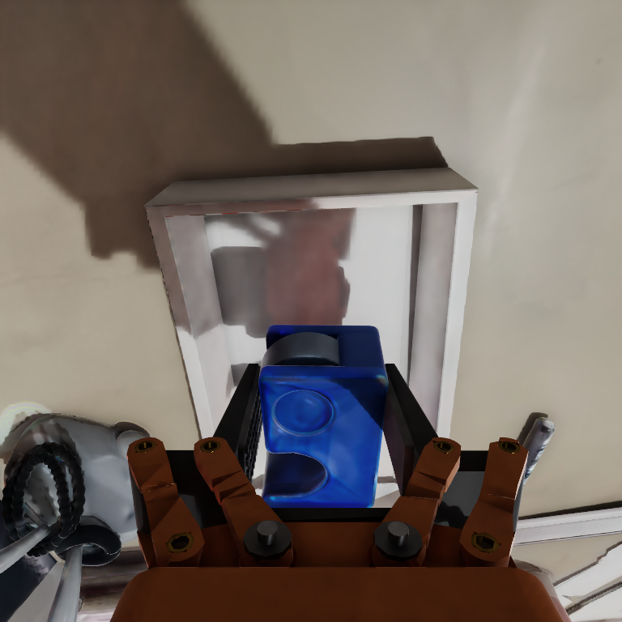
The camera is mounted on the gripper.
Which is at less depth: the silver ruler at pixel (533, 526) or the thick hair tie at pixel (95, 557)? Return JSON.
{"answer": "thick hair tie"}

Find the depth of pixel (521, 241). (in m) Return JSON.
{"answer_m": 0.230}

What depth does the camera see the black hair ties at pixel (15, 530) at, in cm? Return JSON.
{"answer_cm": 28.2}

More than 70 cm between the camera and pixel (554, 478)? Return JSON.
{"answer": false}

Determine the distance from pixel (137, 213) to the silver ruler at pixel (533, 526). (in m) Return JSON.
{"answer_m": 0.340}

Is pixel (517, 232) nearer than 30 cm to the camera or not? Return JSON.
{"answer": true}

